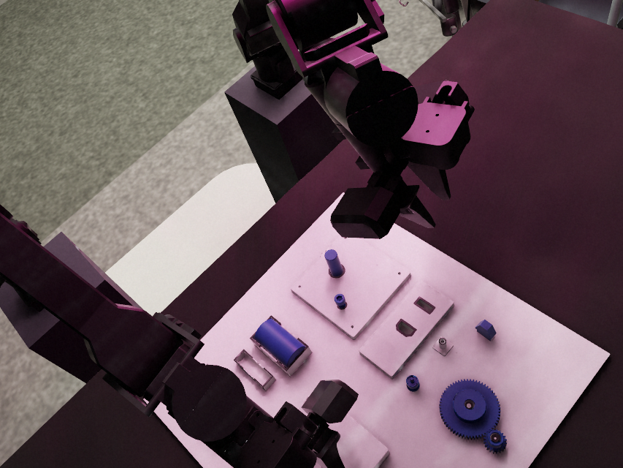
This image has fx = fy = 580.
Please tell me the depth of point 537,65 as seen from the camera. Measure in centimeters. Just the number. -> 87.9
Give the 3D distance separating the light stand at 448,22 and the large blue gear at 486,402. Measure in centimeters. Just the number. -> 63.1
I need to know: is the large blue gear at 486,402 nearer the camera than the light stand at 448,22 is? (Y/N) -> Y.
I want to know how far the large blue cylinder at 280,346 is from the camera. Measure in centimeters. Just the number. -> 68.0
How far from the camera would you say point 3,237 is, in centimeters? Just the number. -> 46.6
Less than 50 cm between the lens and point 559,233? (Y/N) -> N.
Find the distance between point 3,237 and the large blue cylinder at 280,346. Measure in centimeters. Just the number. -> 33.1
